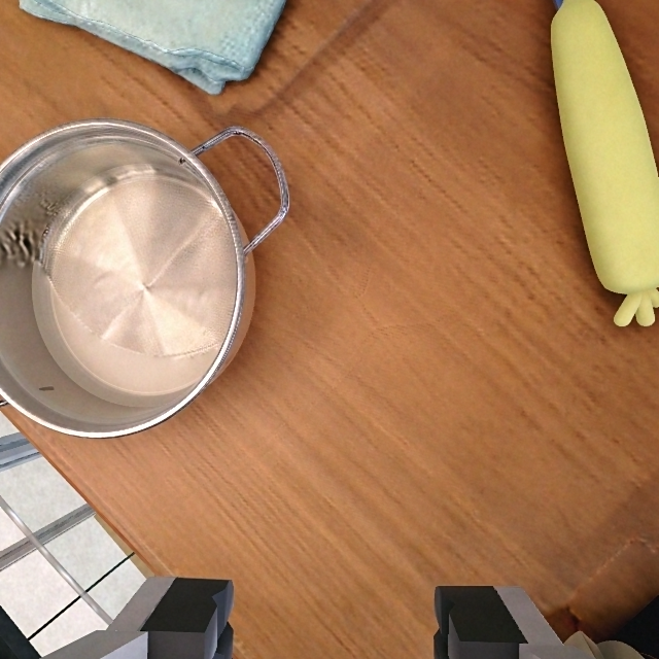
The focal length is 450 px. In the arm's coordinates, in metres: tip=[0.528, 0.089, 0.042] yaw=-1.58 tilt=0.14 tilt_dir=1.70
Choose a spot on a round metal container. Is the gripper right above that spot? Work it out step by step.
Round metal container: pixel (155, 277)
Where the gripper would land: (367, 477)
Gap right in the image ≈ -0.080 m
Gap up in the image ≈ 0.070 m
Image right, in the arm's axes = (cos(yaw), sin(yaw)) = (cos(-1.58), sin(-1.58)) = (-0.009, -1.000)
Image up, in the arm's axes = (-sin(yaw), cos(yaw)) = (1.000, -0.009)
Move = gap right * image right + gap up * image up = -0.080 * (-0.009, -1.000) + 0.070 * (1.000, -0.009) = (0.071, 0.079) m
Target = tip + move = (0.528, 0.089) + (0.071, 0.079) = (0.599, 0.168) m
Length of the move = sqrt(0.071^2 + 0.079^2) = 0.106 m
Lined up (within 0.02 m)? 0.106 >= 0.02, so no
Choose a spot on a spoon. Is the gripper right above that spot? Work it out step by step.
Spoon: pixel (618, 205)
Where the gripper would land: (367, 477)
Gap right in the image ≈ 0.072 m
Gap up in the image ≈ 0.089 m
Image right, in the arm's axes = (cos(yaw), sin(yaw)) = (cos(-1.58), sin(-1.58)) = (-0.009, -1.000)
Image up, in the arm's axes = (-sin(yaw), cos(yaw)) = (1.000, -0.009)
Move = gap right * image right + gap up * image up = 0.072 * (-0.009, -1.000) + 0.089 * (1.000, -0.009) = (0.088, -0.073) m
Target = tip + move = (0.528, 0.089) + (0.088, -0.073) = (0.616, 0.016) m
Length of the move = sqrt(0.088^2 + (-0.073)^2) = 0.114 m
Lined up (within 0.02 m)? 0.114 >= 0.02, so no
